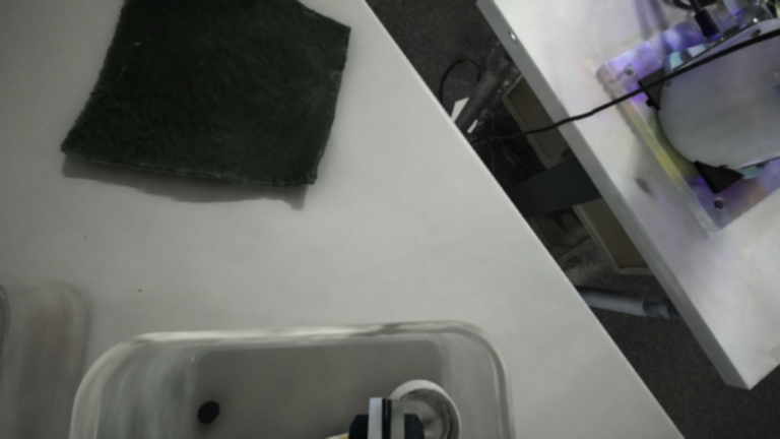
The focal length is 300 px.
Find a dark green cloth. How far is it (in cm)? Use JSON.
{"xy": [192, 110], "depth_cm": 17.2}
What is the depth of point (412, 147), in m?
0.198
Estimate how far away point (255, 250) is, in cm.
17.8
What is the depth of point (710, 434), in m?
1.084
